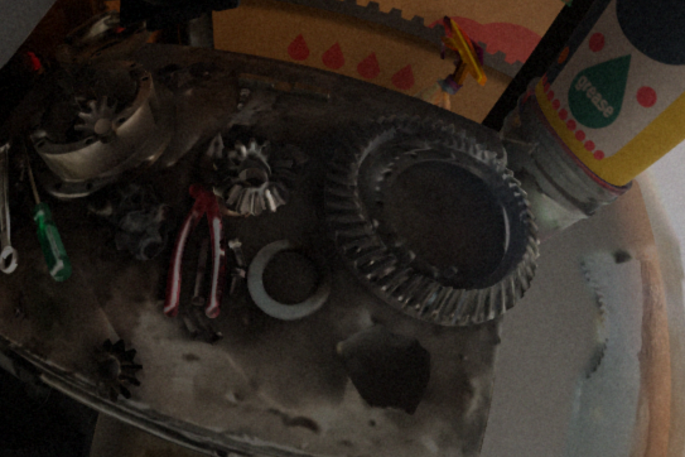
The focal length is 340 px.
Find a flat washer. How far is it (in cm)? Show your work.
Location: (307, 307)
Opposite edges: (247, 280), (331, 280)
Size in pixels = 331 - 247 = 84 px
Actual size ≈ 8.4 cm
Distance from the camera = focal length · actual size / size in pixels = 340 · 8.4 / 84 = 34.0 cm
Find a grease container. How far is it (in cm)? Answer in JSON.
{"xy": [650, 58], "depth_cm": 31.0}
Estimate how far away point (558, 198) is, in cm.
67.0
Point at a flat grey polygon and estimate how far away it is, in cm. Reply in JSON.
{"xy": [366, 362], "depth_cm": 31.8}
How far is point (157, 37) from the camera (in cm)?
63.8
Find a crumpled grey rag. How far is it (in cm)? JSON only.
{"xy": [134, 229], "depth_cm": 30.2}
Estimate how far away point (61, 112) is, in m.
0.31
